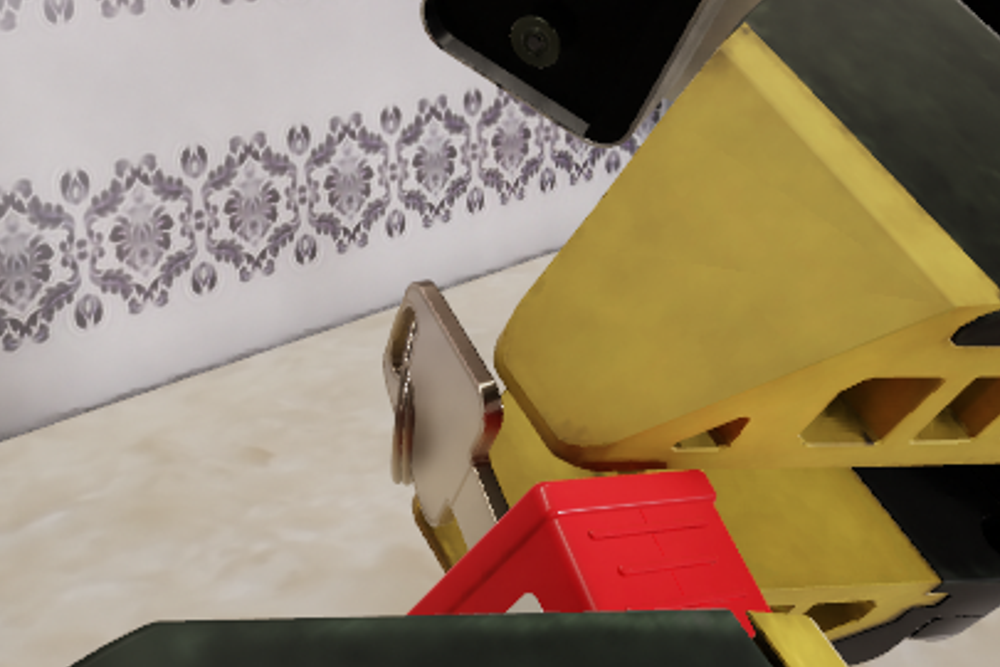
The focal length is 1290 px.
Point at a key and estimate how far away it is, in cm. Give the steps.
Position in the image: (448, 376)
Opposite edges: (435, 284), (452, 520)
Size in pixels = √((452 − 435)² + (520 − 284)²) = 237 px
Physical size ≈ 2.4 cm
Distance = focal length × physical size / size in pixels = 1290 × 2.4 / 237 = 13.1 cm
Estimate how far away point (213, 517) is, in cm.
47.1
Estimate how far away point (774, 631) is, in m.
0.063
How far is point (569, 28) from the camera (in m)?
0.207
